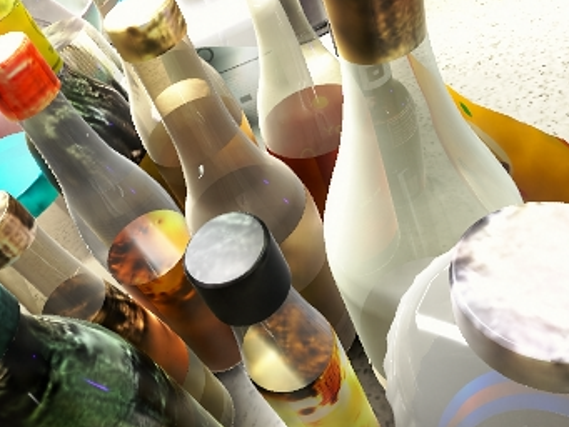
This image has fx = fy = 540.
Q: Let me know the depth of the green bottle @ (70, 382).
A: 7 in
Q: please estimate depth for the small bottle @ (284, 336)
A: 7 in
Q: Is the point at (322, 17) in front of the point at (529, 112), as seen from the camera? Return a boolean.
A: false
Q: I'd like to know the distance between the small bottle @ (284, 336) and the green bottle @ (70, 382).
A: 3 in
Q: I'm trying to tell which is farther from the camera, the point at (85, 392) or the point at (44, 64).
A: the point at (44, 64)
